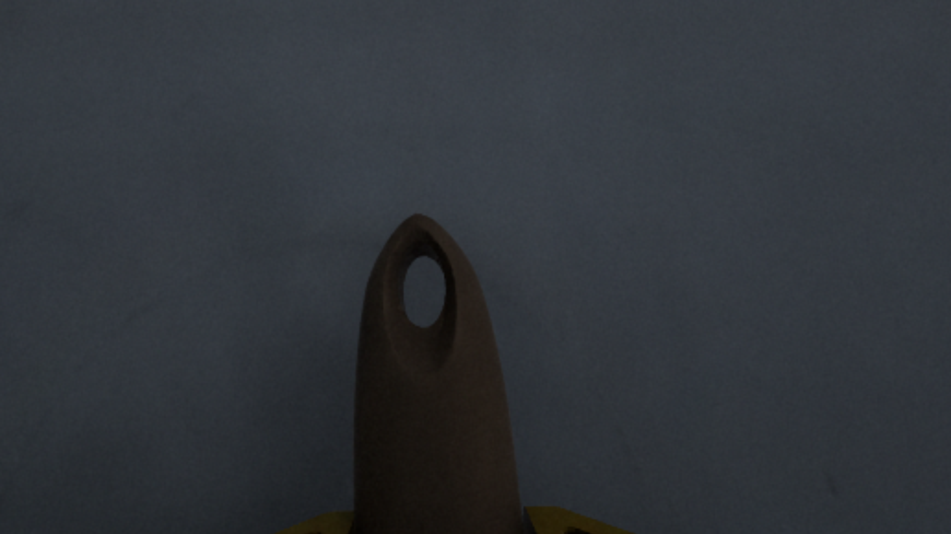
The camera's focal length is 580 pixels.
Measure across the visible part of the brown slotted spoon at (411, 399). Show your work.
Real size ≈ 2.3 cm
Edges: (354, 401), (506, 396)
Size in pixels = √((506 − 354)² + (401 − 396)²) = 152 px
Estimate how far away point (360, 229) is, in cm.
15.4
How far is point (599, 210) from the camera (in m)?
0.156
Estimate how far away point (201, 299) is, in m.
0.148
